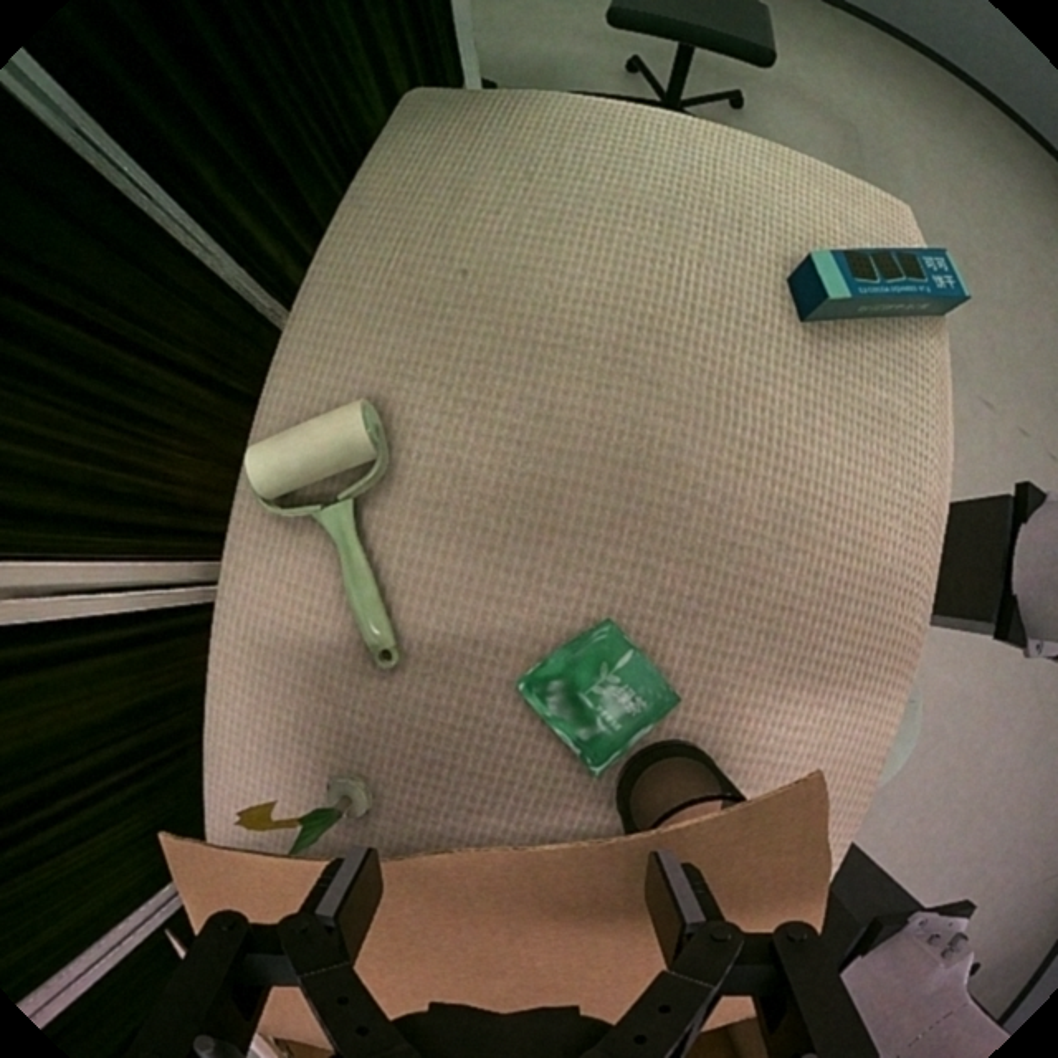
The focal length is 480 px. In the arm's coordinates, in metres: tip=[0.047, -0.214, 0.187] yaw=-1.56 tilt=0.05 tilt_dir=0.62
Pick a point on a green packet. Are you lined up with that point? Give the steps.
Green packet: pixel (599, 723)
Spot straight below the gripper: (529, 696)
Error right in the picture ≈ 0.050 m
Error up in the picture ≈ -0.020 m
Picture right, in the arm's axes = (cos(yaw), sin(yaw)) = (cos(-1.56), sin(-1.56)) = (0.011, -1.000)
Picture up, in the arm's axes = (-sin(yaw), cos(yaw)) = (1.000, 0.011)
Move = error right * picture right + error up * picture up = 0.050 * (0.011, -1.000) + (-0.020) * (1.000, 0.011) = (-0.019, -0.050) m
Target = tip + move = (0.047, -0.214) + (-0.019, -0.050) = (0.028, -0.264) m
Distance to move = sqrt((-0.019)^2 + (-0.050)^2) = 0.053 m
Lined up (within 0.02 m)? 0.053 >= 0.02, so no
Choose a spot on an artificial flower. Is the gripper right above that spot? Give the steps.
Artificial flower: pixel (352, 789)
Spot straight below the gripper: (529, 696)
Error right in the picture ≈ -0.139 m
Error up in the picture ≈ -0.085 m
Picture right, in the arm's axes = (cos(yaw), sin(yaw)) = (cos(-1.56), sin(-1.56)) = (0.011, -1.000)
Picture up, in the arm's axes = (-sin(yaw), cos(yaw)) = (1.000, 0.011)
Move = error right * picture right + error up * picture up = -0.139 * (0.011, -1.000) + (-0.085) * (1.000, 0.011) = (-0.087, 0.138) m
Target = tip + move = (0.047, -0.214) + (-0.087, 0.138) = (-0.040, -0.076) m
Distance to move = sqrt((-0.087)^2 + 0.138^2) = 0.163 m
Lined up (within 0.02 m)? 0.163 >= 0.02, so no
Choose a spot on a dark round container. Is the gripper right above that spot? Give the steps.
Dark round container: pixel (680, 766)
Spot straight below the gripper: (529, 696)
Error right in the picture ≈ 0.101 m
Error up in the picture ≈ -0.039 m
Picture right, in the arm's axes = (cos(yaw), sin(yaw)) = (cos(-1.56), sin(-1.56)) = (0.011, -1.000)
Picture up, in the arm's axes = (-sin(yaw), cos(yaw)) = (1.000, 0.011)
Move = error right * picture right + error up * picture up = 0.101 * (0.011, -1.000) + (-0.039) * (1.000, 0.011) = (-0.038, -0.101) m
Target = tip + move = (0.047, -0.214) + (-0.038, -0.101) = (0.009, -0.315) m
Distance to move = sqrt((-0.038)^2 + (-0.101)^2) = 0.108 m
Lined up (within 0.02 m)? 0.108 >= 0.02, so no
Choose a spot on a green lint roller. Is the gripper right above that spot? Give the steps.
Green lint roller: pixel (301, 460)
Spot straight below the gripper: (529, 696)
Error right in the picture ≈ -0.156 m
Error up in the picture ≈ 0.166 m
Picture right, in the arm's axes = (cos(yaw), sin(yaw)) = (cos(-1.56), sin(-1.56)) = (0.011, -1.000)
Picture up, in the arm's axes = (-sin(yaw), cos(yaw)) = (1.000, 0.011)
Move = error right * picture right + error up * picture up = -0.156 * (0.011, -1.000) + 0.166 * (1.000, 0.011) = (0.164, 0.158) m
Target = tip + move = (0.047, -0.214) + (0.164, 0.158) = (0.211, -0.056) m
Distance to move = sqrt(0.164^2 + 0.158^2) = 0.228 m
Lined up (within 0.02 m)? 0.228 >= 0.02, so no
